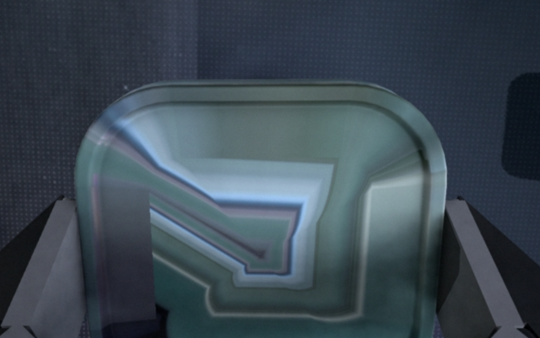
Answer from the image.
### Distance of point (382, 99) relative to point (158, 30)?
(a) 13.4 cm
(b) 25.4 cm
(a)

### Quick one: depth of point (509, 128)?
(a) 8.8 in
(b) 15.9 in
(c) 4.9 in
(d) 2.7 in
(a)

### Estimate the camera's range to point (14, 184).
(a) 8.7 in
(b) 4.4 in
(a)

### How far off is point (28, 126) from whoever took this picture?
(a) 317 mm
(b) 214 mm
(b)

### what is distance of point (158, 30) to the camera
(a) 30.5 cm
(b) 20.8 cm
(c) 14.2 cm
(b)

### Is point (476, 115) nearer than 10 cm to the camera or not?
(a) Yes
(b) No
(b)

